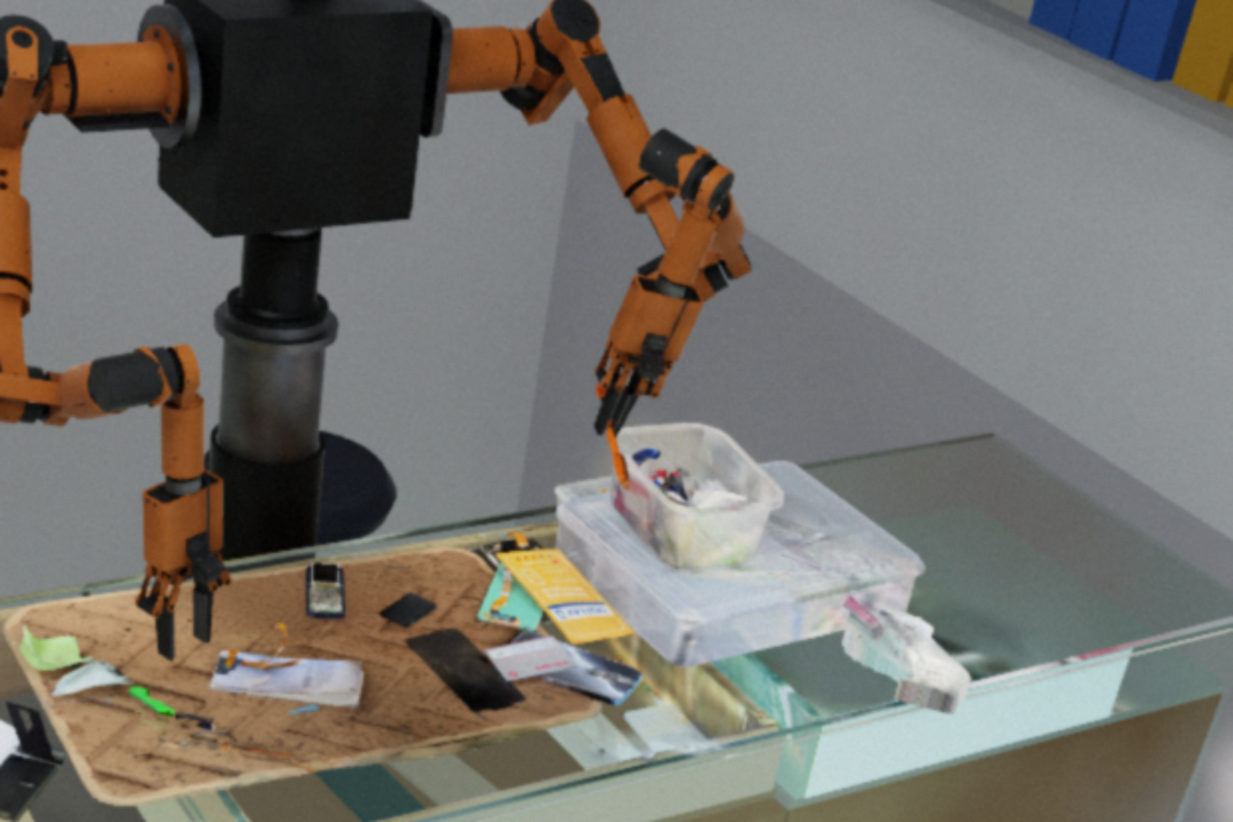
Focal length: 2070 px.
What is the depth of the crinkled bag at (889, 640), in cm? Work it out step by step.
Real span ≈ 18.7 cm
Endpoints: (846, 600), (957, 702)
Apparent span = √((957 − 846)² + (702 − 600)²) = 151 px
Distance from the camera = focal length × real span ÷ apparent span = 2070 × 18.7 ÷ 151 = 256.4 cm
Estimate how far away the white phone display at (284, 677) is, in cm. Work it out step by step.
Real span ≈ 16.9 cm
Endpoints: (213, 672), (360, 684)
Apparent span = √((360 − 213)² + (684 − 672)²) = 147 px
Distance from the camera = focal length × real span ÷ apparent span = 2070 × 16.9 ÷ 147 = 238.0 cm
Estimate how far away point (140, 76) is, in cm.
243.4
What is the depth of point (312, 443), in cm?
281.3
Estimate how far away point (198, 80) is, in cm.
242.6
